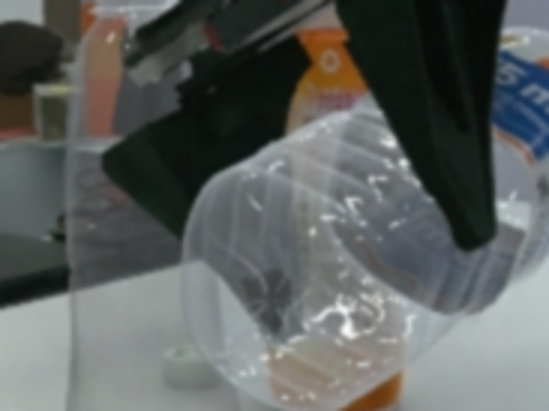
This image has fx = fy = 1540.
- the surface at (169,151) z distance from camera: 0.460 m
- the surface at (328,73) distance from lens: 0.676 m
- which nearer the surface at (490,67) or the surface at (16,220): the surface at (490,67)
- closer to camera (the surface at (10,358) vs the surface at (229,88)): the surface at (229,88)
